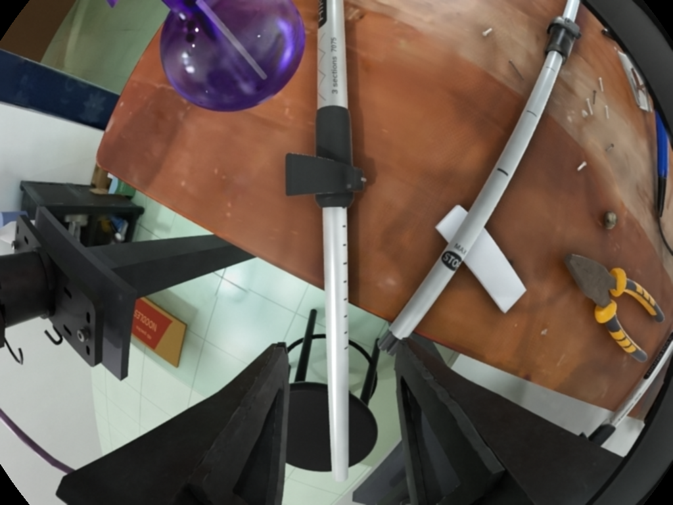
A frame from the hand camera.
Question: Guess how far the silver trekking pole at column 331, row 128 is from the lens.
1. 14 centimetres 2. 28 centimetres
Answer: 1

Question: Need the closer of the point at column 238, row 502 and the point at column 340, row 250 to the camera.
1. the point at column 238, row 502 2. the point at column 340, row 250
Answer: 1

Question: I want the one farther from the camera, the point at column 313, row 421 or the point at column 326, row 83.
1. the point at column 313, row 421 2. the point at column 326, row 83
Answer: 1

